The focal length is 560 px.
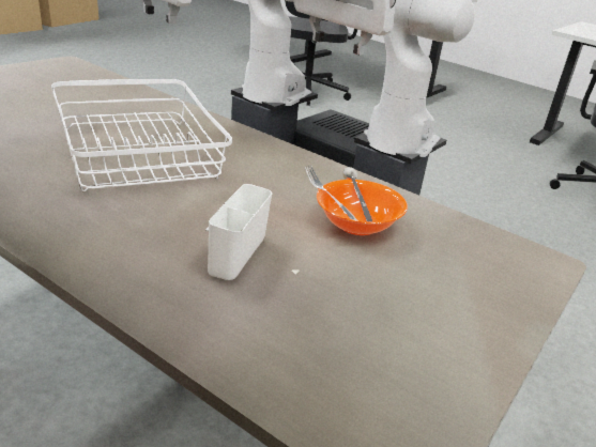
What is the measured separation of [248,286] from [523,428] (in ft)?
3.833

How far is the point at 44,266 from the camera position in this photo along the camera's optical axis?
0.884m

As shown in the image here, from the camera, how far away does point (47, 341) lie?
1774 mm

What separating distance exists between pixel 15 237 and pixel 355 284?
1.827 ft

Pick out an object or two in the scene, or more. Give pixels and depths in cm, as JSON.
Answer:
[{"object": "white cutlery holder", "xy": [240, 216], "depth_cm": 91.6}, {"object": "white wire dish rack", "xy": [198, 103], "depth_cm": 129.8}]

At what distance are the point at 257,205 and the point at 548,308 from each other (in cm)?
52.3

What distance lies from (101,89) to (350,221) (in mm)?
948

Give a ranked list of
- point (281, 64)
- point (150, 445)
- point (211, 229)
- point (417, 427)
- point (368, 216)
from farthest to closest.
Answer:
point (281, 64) > point (150, 445) > point (368, 216) > point (211, 229) > point (417, 427)

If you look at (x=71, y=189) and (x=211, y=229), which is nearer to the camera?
(x=211, y=229)

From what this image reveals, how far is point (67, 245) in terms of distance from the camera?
93.8 centimetres

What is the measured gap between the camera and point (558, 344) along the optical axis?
6.442 ft

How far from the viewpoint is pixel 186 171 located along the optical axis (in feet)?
3.975

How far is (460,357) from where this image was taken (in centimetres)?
78.6

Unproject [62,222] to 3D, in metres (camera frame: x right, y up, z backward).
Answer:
(-0.402, 0.000, -0.995)

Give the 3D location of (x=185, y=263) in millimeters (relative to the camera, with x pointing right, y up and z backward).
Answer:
(-181, -65, -924)

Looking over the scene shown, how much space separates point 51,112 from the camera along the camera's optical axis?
4.637 ft

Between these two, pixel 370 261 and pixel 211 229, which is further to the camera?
pixel 370 261

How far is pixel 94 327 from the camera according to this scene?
72.59 inches
